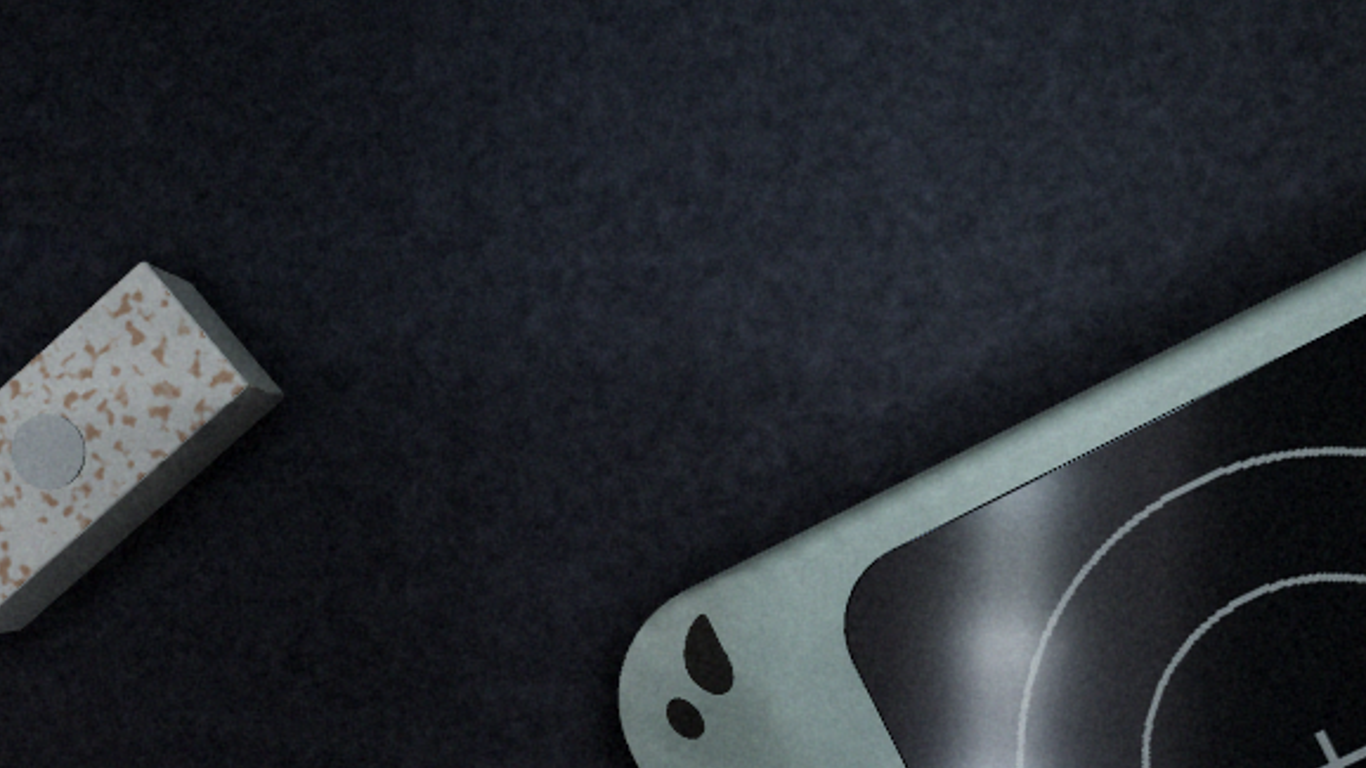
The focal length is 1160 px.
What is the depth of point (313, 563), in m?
0.23
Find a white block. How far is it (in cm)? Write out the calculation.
Position in the image: (128, 374)
Opposite edges: (6, 383), (134, 529)
Apparent size = sqrt((134 - 6)^2 + (529 - 383)^2) = 194 px
Real size ≈ 3.5 cm
Depth = focal length * real size / apparent size = 1160 * 3.5 / 194 = 20.9 cm
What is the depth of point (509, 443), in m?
0.23
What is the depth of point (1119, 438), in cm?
18.8
